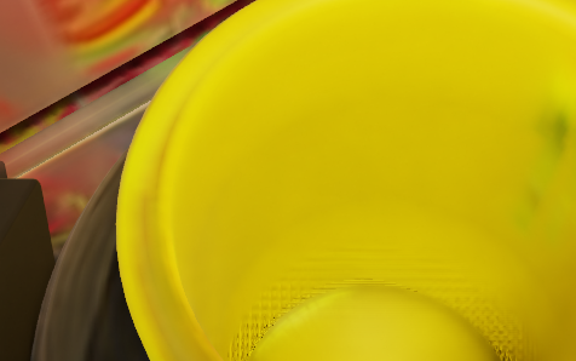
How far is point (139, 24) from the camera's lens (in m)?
0.115

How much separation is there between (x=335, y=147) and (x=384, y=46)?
1.1cm

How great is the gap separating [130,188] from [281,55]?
0.040ft

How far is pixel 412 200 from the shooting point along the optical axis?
0.233 feet

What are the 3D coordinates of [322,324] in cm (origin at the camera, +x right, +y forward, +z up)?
(0.3, 8.7, -1.4)

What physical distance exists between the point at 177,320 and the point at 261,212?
25mm

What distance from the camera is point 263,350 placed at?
0.284ft

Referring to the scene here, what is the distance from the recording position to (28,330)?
0.068 meters

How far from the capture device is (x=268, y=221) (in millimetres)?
67

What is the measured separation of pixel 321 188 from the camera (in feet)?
0.221

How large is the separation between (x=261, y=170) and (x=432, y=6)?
0.016 meters

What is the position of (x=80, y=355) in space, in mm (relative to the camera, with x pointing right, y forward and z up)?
(-12, 53, -10)

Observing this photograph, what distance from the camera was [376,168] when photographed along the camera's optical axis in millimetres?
67

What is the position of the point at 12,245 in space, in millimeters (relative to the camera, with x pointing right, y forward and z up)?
(-19, 64, -4)

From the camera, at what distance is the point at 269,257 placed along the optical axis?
0.072 m

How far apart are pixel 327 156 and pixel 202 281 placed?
0.013 meters

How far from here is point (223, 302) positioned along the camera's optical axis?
0.067 m

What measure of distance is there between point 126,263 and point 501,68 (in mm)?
25
